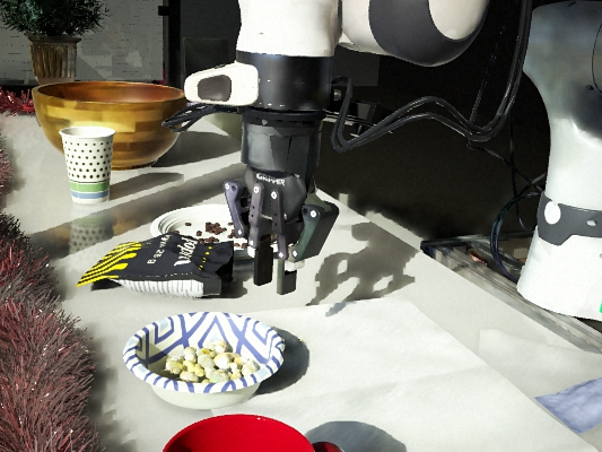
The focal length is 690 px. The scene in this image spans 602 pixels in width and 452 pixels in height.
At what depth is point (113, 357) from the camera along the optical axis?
68.4 cm

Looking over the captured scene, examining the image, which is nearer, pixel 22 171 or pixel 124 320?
pixel 124 320

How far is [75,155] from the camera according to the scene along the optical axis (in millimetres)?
1114

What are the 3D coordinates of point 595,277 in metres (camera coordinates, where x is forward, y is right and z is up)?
(0.868, 0.375, -0.065)

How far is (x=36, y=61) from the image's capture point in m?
1.669

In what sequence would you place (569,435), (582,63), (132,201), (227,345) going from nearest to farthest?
(569,435), (227,345), (582,63), (132,201)

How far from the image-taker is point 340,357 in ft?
2.299

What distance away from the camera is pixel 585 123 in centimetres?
84.5

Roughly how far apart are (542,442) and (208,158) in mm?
1063

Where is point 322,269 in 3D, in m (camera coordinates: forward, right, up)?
(0.933, 0.029, -0.059)

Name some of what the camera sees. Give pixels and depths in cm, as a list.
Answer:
- blue small wrapper [595,403]: 61.6 cm
- white patterned paper cup [95,154]: 111.7 cm

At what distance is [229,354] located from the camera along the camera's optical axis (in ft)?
2.223

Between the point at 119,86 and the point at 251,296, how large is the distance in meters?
0.861

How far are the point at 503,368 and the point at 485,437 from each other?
0.429ft

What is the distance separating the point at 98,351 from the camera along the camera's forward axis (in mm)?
692

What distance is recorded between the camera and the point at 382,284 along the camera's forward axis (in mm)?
896

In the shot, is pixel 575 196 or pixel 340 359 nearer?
pixel 340 359

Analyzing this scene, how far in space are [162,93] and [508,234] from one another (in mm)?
794
